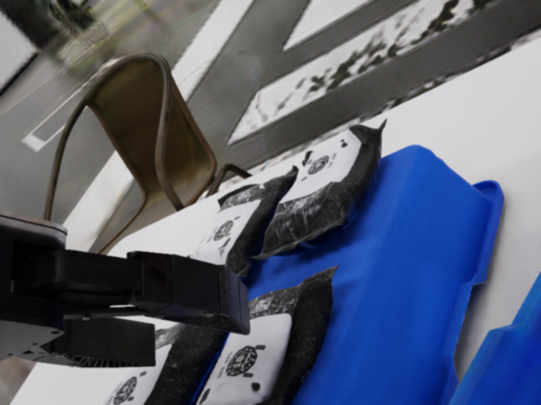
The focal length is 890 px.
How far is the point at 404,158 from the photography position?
666mm

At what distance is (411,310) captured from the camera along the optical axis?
0.579 m

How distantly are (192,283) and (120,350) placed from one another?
0.108 meters

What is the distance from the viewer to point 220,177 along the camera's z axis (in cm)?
238.3

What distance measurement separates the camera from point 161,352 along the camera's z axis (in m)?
0.599

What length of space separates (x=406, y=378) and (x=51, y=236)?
0.803 ft

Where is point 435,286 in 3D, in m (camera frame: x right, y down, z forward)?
(0.111, 0.057, 0.603)

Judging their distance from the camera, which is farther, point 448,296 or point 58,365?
point 58,365

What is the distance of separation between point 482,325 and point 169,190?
158.4 cm

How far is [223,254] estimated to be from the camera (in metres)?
0.680

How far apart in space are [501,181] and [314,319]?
9.91 inches

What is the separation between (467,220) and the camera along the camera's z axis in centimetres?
65.9

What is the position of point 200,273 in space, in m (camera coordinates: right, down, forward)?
(-0.035, 0.035, 0.443)

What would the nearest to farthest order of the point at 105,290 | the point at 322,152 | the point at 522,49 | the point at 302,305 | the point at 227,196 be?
the point at 105,290 < the point at 302,305 < the point at 322,152 < the point at 227,196 < the point at 522,49

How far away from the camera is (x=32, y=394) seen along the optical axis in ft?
3.564

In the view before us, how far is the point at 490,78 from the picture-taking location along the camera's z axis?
0.864 meters

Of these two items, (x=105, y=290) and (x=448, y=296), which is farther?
(x=448, y=296)
